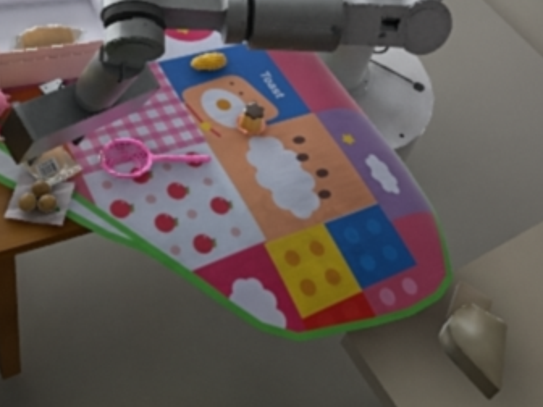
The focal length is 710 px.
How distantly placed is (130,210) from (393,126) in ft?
2.35

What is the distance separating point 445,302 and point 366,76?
2.160 ft

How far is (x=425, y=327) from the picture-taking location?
3.478ft

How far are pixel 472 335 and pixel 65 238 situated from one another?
57.3 cm

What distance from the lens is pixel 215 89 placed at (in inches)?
46.12

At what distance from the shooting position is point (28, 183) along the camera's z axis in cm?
98.4

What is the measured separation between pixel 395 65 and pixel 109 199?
0.89 metres

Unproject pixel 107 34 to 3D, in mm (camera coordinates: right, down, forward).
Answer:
(-156, -160, 672)

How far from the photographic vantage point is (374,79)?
1.60 meters

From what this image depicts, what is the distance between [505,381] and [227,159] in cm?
51.2

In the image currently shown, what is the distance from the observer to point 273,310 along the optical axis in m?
0.97

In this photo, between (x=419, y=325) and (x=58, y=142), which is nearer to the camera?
(x=58, y=142)

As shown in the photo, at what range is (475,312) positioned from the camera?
3.433 feet

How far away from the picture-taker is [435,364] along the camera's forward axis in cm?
102.8

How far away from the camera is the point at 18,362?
1304 millimetres

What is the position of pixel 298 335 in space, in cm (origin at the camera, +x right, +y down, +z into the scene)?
(3.6, 16.9, 96.3)

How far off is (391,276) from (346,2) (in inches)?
18.25

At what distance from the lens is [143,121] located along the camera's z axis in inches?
43.13

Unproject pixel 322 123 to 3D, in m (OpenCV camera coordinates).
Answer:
(0.085, -0.133, 1.174)
